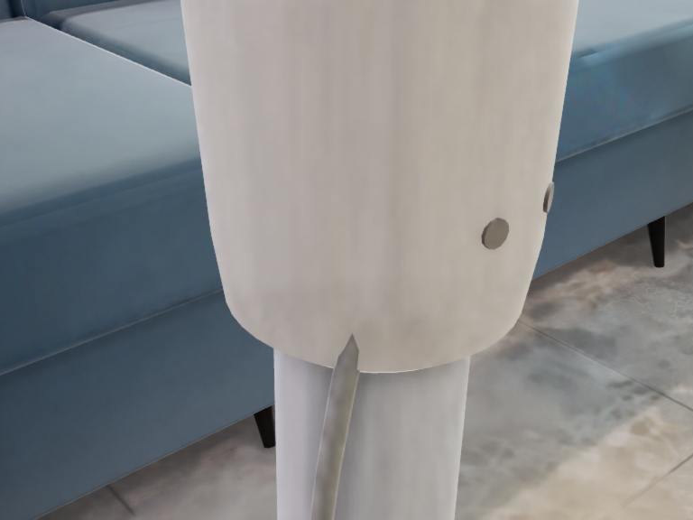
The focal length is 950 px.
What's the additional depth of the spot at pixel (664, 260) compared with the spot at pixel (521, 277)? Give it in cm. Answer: 132 centimetres.
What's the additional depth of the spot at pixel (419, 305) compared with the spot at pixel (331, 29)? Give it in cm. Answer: 2 centimetres.
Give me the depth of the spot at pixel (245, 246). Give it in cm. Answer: 15 centimetres.
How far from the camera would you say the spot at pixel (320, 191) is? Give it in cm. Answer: 14 centimetres.
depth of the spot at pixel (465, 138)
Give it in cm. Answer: 14 centimetres.
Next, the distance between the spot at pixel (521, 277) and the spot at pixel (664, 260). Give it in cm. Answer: 140 centimetres.
